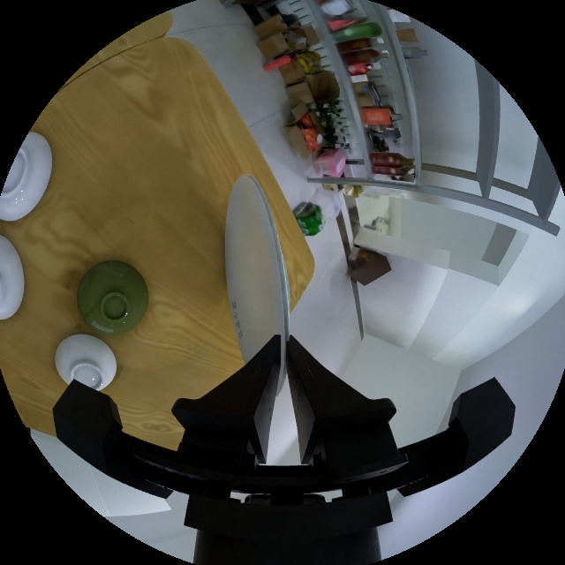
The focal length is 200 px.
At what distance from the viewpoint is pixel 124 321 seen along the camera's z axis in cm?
19.1

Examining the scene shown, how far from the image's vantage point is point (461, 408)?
1.56 inches

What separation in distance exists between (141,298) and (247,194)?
177 millimetres

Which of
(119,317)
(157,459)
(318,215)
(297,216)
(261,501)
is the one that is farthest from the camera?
(297,216)

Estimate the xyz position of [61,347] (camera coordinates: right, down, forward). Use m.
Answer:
(-0.266, 0.078, 0.130)

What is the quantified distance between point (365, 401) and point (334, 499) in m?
0.05

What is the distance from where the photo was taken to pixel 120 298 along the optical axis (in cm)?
18.1

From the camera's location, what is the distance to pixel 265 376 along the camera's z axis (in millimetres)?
72

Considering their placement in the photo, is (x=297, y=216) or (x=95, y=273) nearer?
(x=95, y=273)

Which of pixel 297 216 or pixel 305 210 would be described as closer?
pixel 305 210

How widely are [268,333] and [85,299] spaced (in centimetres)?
21.3

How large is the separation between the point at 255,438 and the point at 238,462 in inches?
0.44

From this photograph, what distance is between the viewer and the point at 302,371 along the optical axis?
0.08 metres

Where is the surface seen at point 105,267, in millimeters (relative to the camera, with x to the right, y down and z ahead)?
(-198, -16, 167)

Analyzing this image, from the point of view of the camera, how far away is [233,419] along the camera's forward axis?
0.05m

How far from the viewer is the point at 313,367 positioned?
7.9 cm

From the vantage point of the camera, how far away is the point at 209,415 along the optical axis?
0.162 ft
